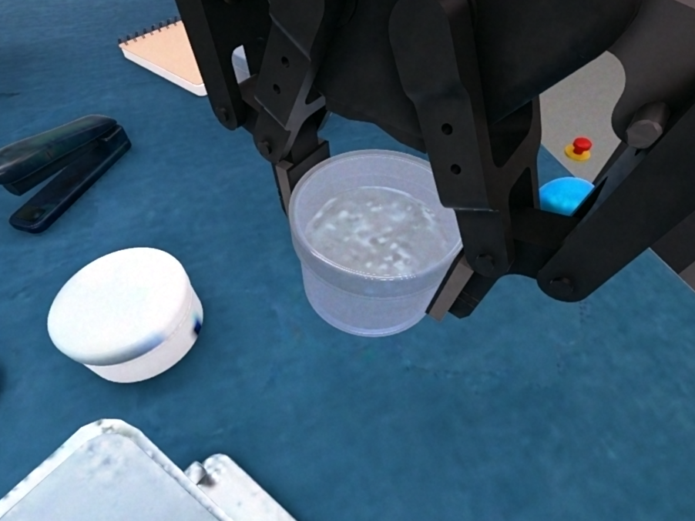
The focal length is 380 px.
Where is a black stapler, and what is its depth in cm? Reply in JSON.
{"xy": [66, 143], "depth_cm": 30.3}
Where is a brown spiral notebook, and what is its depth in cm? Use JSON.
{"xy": [164, 51], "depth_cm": 44.7}
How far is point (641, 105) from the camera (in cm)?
6.6
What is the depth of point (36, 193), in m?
0.312
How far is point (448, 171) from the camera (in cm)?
8.4
